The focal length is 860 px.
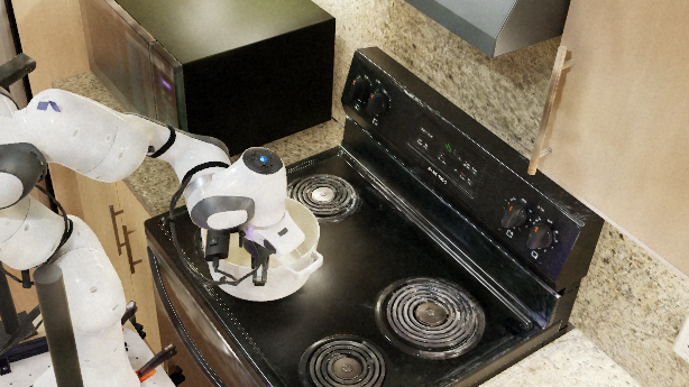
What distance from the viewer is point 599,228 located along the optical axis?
1691 millimetres

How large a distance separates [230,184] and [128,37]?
89.2 cm

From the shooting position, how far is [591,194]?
128.9 cm

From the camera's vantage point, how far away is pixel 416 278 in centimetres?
191.4

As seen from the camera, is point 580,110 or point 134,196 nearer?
point 580,110

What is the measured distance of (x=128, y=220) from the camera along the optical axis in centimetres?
242.7

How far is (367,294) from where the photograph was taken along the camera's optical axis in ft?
6.147

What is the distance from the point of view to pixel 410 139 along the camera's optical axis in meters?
1.988

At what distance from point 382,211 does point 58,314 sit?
111.3 centimetres

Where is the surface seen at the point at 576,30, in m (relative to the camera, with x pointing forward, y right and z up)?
(1.204, 0.325, 0.228)

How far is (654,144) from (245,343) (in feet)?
3.050

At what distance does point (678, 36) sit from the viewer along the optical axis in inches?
42.04

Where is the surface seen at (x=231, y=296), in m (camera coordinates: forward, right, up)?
(1.849, -0.243, -0.223)

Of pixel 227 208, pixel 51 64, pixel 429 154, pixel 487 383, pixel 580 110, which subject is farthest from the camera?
pixel 51 64

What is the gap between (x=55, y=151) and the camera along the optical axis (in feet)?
4.082

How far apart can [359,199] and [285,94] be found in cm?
36.8

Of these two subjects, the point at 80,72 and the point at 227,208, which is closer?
the point at 227,208
